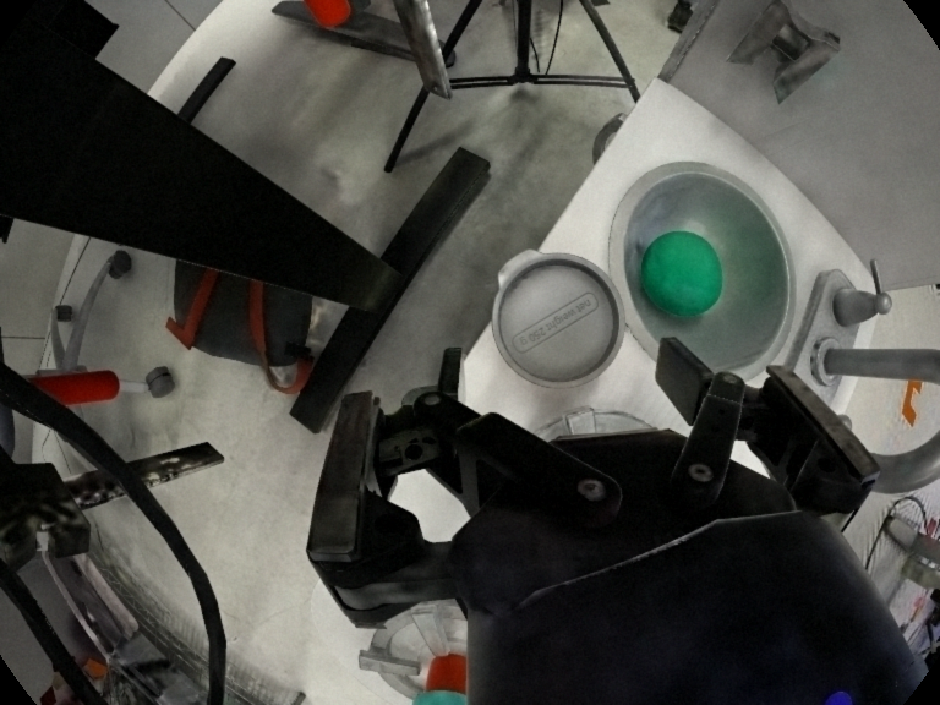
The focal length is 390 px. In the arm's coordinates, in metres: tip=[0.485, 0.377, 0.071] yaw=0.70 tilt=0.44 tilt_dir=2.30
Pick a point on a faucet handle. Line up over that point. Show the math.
Faucet handle: at (848, 300)
Where the gripper would land: (551, 350)
Error right in the image: about 0.246 m
Error up in the image: about 0.025 m
Image right, in the arm's axes = (cos(yaw), sin(yaw)) = (cos(0.70), sin(0.70)) = (0.765, 0.644)
Image up, in the arm's axes = (-sin(yaw), cos(yaw)) = (-0.644, 0.765)
Move = error right * image right + error up * image up = 0.246 * (0.765, 0.644) + 0.025 * (-0.644, 0.765) = (0.172, 0.178) m
Target = tip + move = (0.485, 0.377) + (0.172, 0.178) = (0.657, 0.555) m
Length of the move = sqrt(0.172^2 + 0.178^2) = 0.248 m
Lined up before the move (within 0.02 m)? 0.248 >= 0.02, so no
